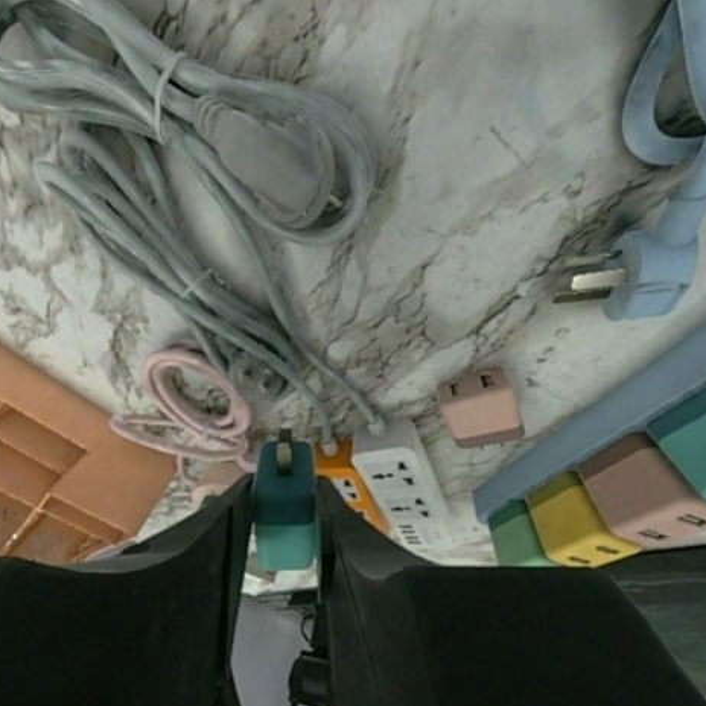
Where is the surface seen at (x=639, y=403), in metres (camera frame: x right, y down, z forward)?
(0.151, 0.036, 0.191)

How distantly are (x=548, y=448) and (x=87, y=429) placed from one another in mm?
396

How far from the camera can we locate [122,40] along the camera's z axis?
0.391 ft

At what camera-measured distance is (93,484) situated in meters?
0.22

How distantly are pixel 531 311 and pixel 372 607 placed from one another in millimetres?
185

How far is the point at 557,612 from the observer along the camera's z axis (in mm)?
25

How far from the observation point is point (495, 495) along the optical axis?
248 mm

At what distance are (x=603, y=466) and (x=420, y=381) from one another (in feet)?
0.37

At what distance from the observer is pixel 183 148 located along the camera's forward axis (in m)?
0.13

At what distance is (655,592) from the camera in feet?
1.11

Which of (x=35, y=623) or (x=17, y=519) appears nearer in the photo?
(x=35, y=623)

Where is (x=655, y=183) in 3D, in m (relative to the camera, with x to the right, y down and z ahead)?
(0.117, -0.062, 0.160)

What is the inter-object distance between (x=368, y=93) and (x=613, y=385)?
0.21 meters

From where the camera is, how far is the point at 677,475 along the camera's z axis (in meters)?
0.16

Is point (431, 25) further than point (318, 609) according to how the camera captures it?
No

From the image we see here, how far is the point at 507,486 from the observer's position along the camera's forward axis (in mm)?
242

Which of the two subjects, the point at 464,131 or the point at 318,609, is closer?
the point at 464,131

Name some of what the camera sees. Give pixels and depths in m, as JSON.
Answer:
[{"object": "teal plug", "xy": [283, 534], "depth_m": 0.106}, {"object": "blue power strip", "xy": [674, 373], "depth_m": 0.185}]
